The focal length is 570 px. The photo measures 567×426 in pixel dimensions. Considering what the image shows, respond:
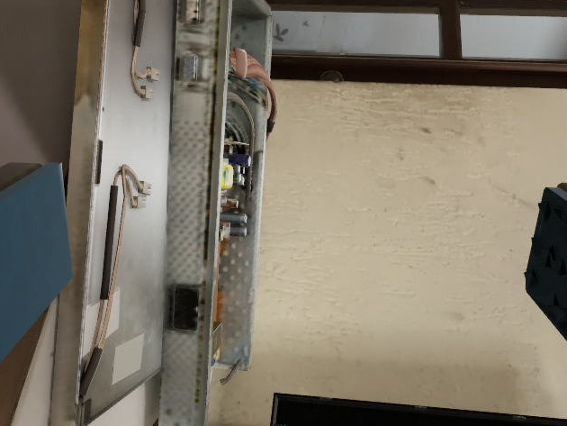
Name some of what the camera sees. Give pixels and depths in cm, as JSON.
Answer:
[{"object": "pinkish-brown cable", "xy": [255, 69], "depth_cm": 43.9}, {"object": "grey board cable", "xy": [236, 97], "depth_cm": 44.4}, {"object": "thin beige-pink cable", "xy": [89, 376], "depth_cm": 26.4}]

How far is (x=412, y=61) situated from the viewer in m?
1.023

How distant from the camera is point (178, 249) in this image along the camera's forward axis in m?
0.370

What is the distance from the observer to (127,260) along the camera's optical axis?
30.9 cm

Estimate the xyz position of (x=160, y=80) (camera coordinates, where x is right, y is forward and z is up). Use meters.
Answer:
(-0.074, 0.343, 0.080)

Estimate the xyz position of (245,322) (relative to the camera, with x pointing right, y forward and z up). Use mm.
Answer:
(-34, 500, -96)

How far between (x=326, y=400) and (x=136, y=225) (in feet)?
0.857

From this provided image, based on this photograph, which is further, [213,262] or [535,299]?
[213,262]

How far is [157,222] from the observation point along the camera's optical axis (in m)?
0.355

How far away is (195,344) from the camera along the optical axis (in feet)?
1.229

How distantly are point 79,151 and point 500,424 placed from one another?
1.360 feet

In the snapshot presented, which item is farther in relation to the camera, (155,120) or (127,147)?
(155,120)

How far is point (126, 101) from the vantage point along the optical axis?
0.965ft

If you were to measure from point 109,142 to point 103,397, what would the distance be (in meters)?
0.129

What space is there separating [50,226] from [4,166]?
0.039ft

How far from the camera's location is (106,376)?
0.955ft

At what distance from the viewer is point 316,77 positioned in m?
1.042

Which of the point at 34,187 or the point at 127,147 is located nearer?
the point at 34,187
